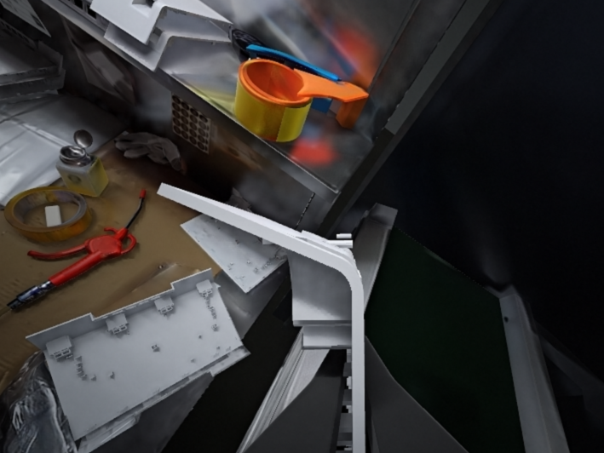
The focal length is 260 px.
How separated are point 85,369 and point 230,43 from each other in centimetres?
52.4

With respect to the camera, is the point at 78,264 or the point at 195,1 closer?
the point at 195,1

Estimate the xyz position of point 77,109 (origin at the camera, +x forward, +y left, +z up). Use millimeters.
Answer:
(774, 513, 282)

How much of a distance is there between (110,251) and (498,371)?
0.80m

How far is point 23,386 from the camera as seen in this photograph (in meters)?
0.47

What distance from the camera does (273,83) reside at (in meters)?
0.37

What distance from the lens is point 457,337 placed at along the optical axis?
1.497 ft

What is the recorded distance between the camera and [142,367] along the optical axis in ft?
1.56

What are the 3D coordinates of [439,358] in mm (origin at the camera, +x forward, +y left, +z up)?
(415, -246, -231)

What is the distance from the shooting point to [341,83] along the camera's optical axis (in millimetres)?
370

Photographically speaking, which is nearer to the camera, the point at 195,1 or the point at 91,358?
the point at 195,1

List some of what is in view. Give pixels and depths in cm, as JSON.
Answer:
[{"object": "yellow orange tape dispenser", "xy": [282, 111], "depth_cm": 31.9}, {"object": "white plastic housing", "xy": [318, 283], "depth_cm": 6.1}, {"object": "red air blow gun", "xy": [100, 249], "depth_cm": 61.4}]

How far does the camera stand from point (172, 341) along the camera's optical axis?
1.636 ft

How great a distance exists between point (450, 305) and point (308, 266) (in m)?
0.57

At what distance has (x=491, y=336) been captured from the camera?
48.6cm

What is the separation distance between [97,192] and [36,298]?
23.2cm

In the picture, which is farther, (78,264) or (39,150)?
(39,150)

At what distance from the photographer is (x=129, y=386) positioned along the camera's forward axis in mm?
462
